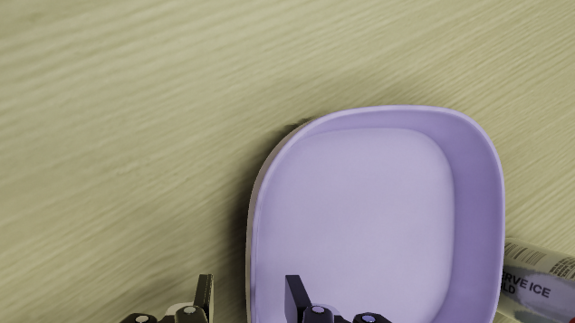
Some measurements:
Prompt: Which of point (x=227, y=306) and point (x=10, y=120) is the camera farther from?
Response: point (x=227, y=306)

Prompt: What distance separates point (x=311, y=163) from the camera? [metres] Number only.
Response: 0.246

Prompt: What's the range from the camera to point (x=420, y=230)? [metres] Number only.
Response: 0.294

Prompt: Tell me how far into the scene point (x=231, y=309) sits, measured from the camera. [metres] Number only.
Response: 0.237

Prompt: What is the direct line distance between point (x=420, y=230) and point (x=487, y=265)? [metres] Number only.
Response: 0.050

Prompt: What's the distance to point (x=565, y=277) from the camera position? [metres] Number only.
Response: 0.280

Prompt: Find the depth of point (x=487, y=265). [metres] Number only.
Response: 0.298

